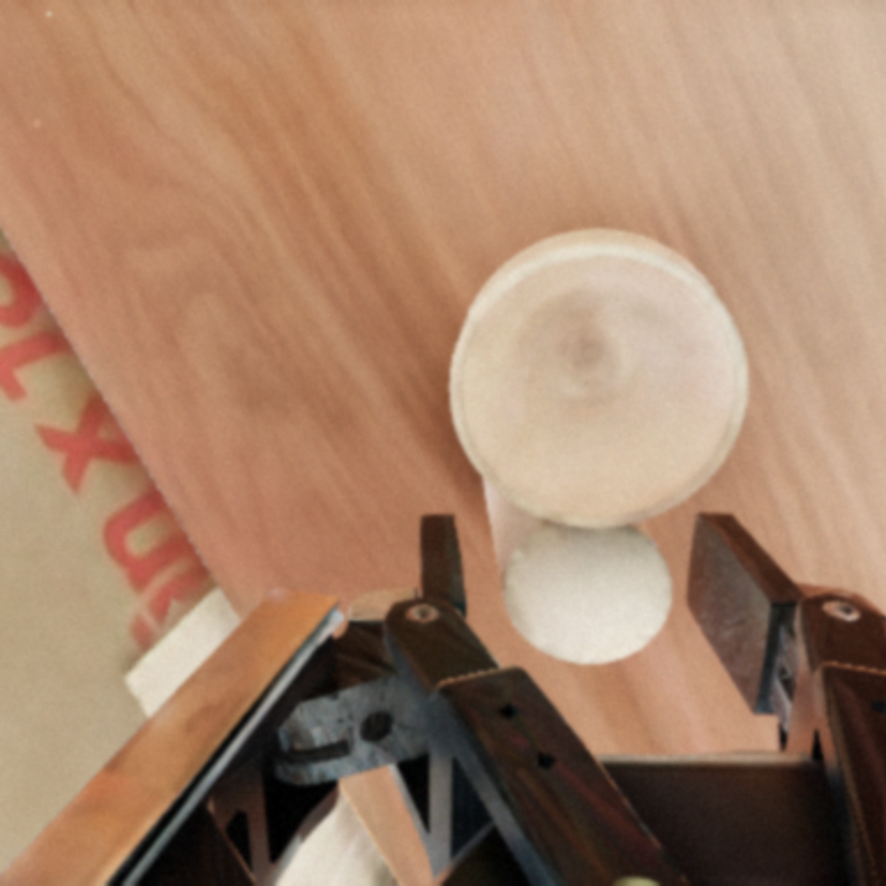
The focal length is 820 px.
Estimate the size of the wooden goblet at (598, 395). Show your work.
True span ~ 4.8 cm
Opposite edges: (598, 228), (598, 528)
Apparent span = 528 - 228 = 300 px
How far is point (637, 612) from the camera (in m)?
0.15
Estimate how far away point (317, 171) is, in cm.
19.7
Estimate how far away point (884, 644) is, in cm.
11.3
